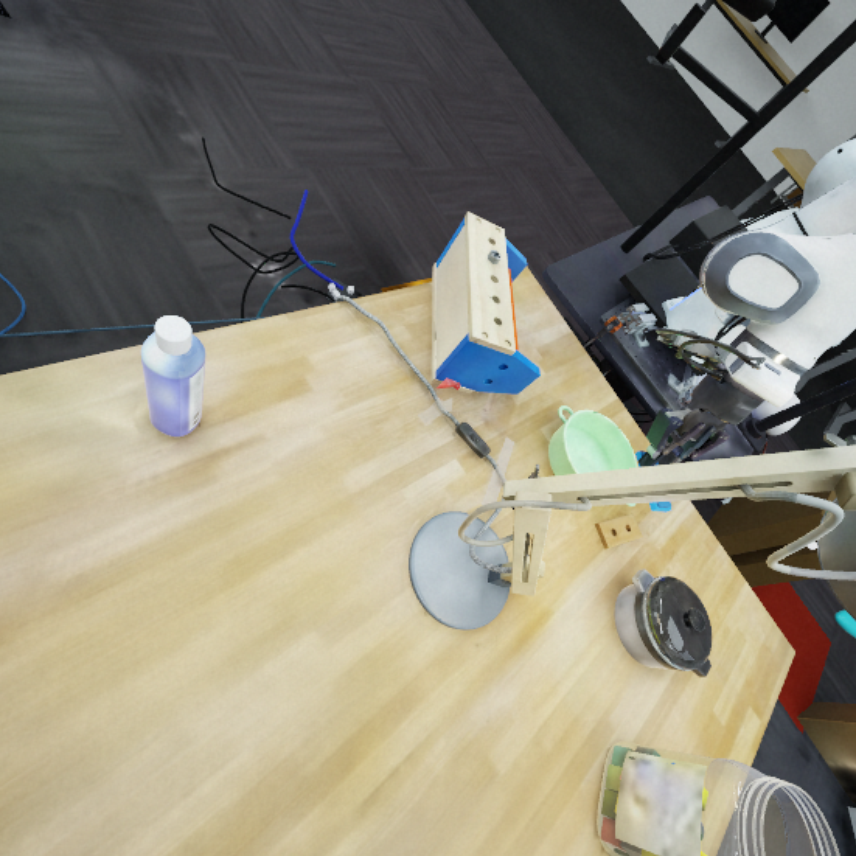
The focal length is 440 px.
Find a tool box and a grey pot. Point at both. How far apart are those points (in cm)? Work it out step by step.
Tool box: at (480, 350), depth ≈ 61.1 cm
Grey pot: at (626, 603), depth ≈ 64.4 cm
Difference across the image ≈ 41.9 cm
Depth difference = 64.4 - 61.1 = 3.3 cm
Straight-line distance = √(difference across the image² + depth difference²) = √(41.9² + 3.3²) = 42.0 cm
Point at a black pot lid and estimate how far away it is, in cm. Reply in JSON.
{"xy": [688, 639], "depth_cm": 60.0}
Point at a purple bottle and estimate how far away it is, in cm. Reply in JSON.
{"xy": [170, 412], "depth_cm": 43.5}
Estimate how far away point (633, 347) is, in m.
0.964
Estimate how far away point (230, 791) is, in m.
0.389
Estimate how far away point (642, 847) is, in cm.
46.3
